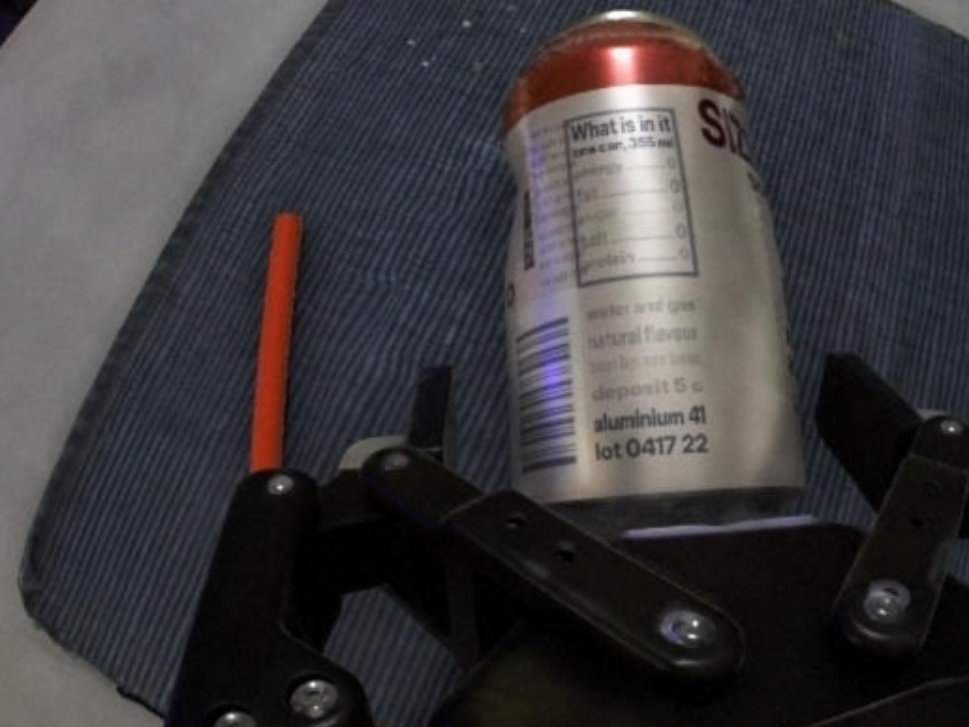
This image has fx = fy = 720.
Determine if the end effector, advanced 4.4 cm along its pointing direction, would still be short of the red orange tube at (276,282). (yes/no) No
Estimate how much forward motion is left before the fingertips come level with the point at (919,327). Looks like 2.5 cm.
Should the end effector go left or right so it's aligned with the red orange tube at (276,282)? My answer: left.
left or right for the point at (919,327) I'm going with right.
